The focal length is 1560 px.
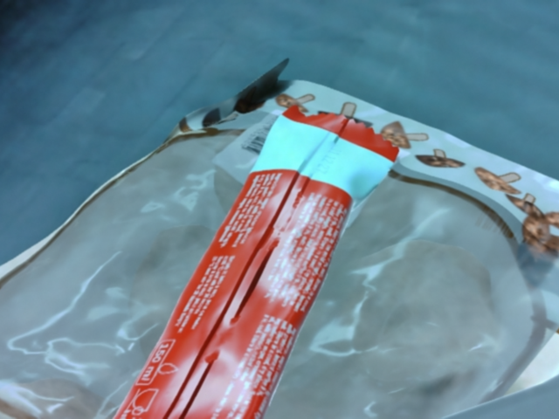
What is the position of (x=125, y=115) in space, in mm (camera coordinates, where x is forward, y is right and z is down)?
(445, -44, -27)

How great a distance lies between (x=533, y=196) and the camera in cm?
39.9

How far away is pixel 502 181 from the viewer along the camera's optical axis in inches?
15.92

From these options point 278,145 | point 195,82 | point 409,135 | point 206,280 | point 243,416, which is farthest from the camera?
point 195,82

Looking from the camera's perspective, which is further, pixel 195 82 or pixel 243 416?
pixel 195 82

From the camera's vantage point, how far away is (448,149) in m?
0.415

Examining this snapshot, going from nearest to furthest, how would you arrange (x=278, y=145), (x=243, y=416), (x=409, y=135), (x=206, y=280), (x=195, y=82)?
1. (x=243, y=416)
2. (x=206, y=280)
3. (x=278, y=145)
4. (x=409, y=135)
5. (x=195, y=82)

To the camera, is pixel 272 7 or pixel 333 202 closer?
pixel 333 202

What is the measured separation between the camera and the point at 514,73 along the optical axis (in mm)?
466

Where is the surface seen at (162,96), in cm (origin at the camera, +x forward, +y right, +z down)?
(45.2, -3.4, -3.3)

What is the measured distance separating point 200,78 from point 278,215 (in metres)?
0.099

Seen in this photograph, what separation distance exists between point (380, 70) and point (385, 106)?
0.015m

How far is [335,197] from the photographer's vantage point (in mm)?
374

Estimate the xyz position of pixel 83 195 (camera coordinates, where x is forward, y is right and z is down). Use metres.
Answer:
(0.424, -0.053, -0.004)

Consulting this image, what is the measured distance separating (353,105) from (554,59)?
3.01 inches

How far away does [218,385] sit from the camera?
1.098ft

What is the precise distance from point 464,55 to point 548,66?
0.084 feet

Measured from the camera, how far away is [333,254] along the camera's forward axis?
0.366m

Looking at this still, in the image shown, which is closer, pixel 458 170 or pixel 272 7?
pixel 458 170

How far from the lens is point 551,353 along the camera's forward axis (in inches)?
14.23

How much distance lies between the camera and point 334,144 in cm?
39.5

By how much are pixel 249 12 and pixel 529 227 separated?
0.431 feet

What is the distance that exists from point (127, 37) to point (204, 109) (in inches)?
2.27
